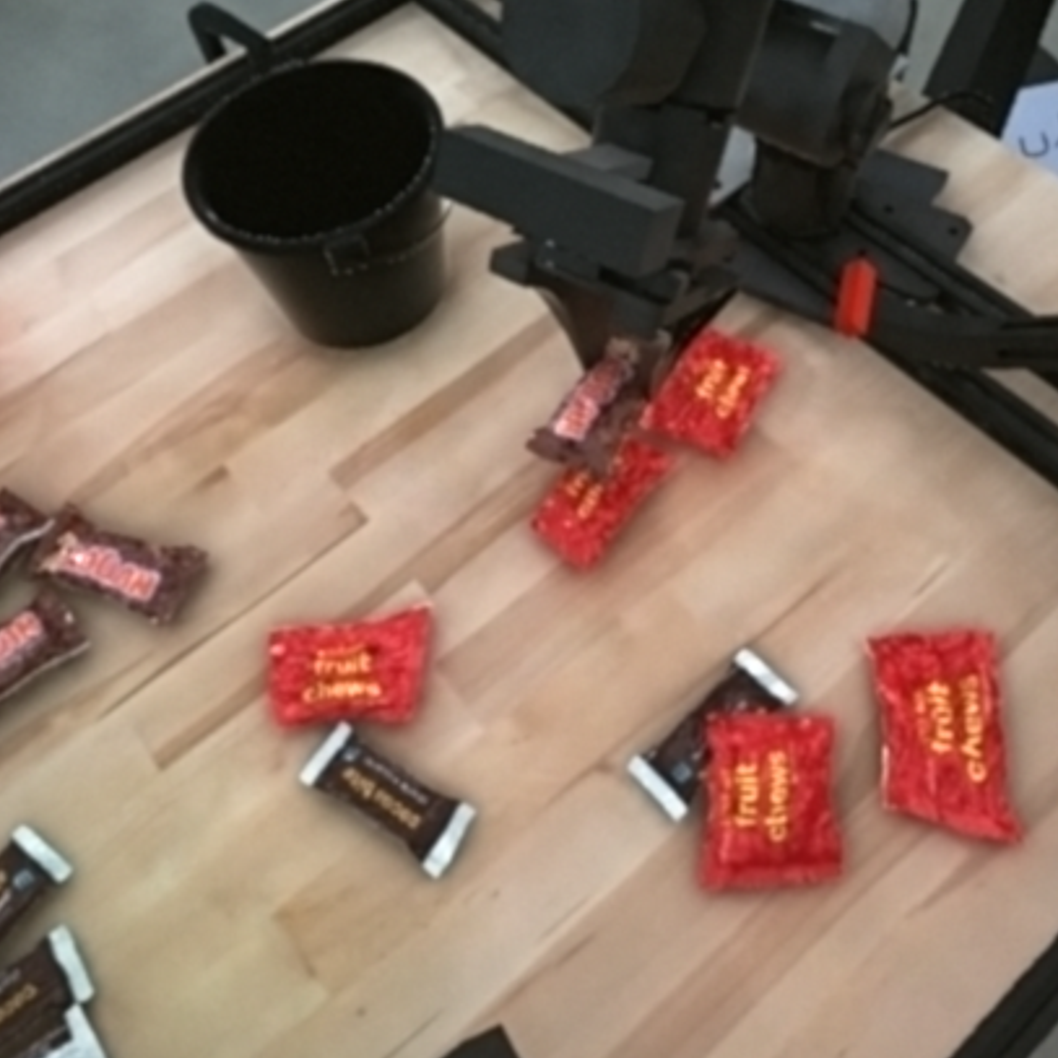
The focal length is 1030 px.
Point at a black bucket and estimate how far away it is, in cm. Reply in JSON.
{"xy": [313, 167], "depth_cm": 65.4}
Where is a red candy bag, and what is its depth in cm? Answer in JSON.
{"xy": [960, 718], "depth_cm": 47.1}
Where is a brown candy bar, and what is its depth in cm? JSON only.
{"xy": [604, 417], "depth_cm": 51.3}
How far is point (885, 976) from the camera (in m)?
0.431
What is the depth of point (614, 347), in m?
0.539
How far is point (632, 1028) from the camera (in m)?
0.430
